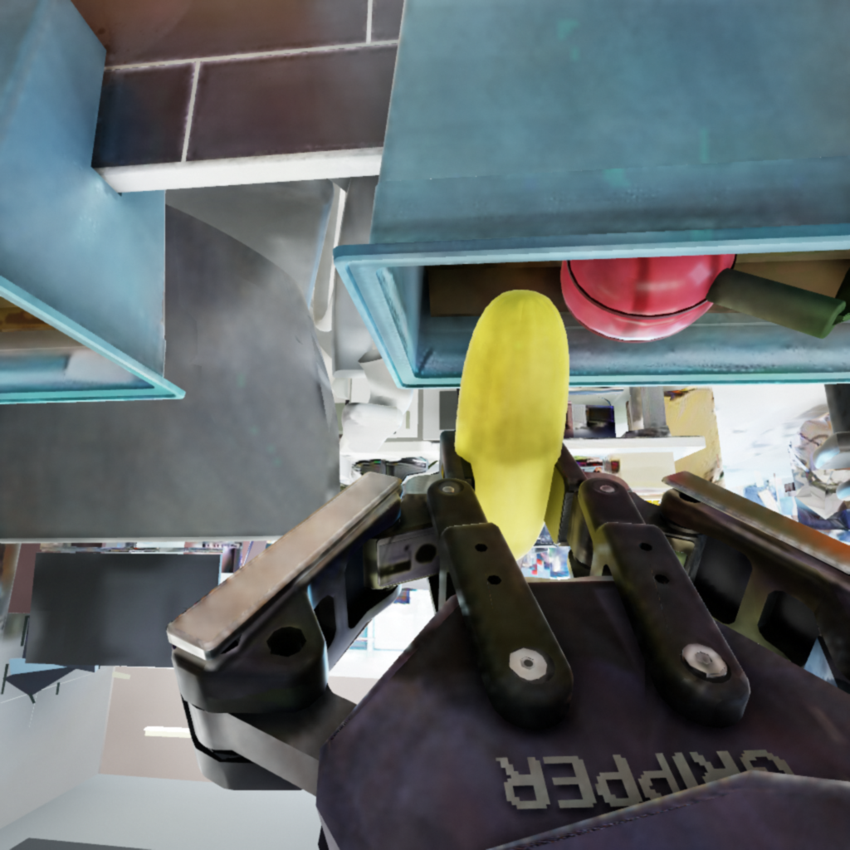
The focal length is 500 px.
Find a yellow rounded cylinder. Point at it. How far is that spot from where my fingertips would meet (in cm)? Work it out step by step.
Where the fingertips would meet: at (496, 452), depth ~ 17.1 cm
Yellow rounded cylinder: at (502, 359), depth ~ 12.5 cm
Ahead = object depth - fingertip depth = 12.5 - 17.1 = -4.6 cm
Right of the fingertips ~ -0.5 cm
Down from the fingertips ~ -2.6 cm
Straight-line distance = sqrt(ahead**2 + right**2 + down**2) = sqrt((-4.6)**2 + (-0.5)**2 + (-2.6)**2) = 5.3 cm
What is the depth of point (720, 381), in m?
0.19
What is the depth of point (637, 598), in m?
0.08
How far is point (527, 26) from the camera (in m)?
0.13
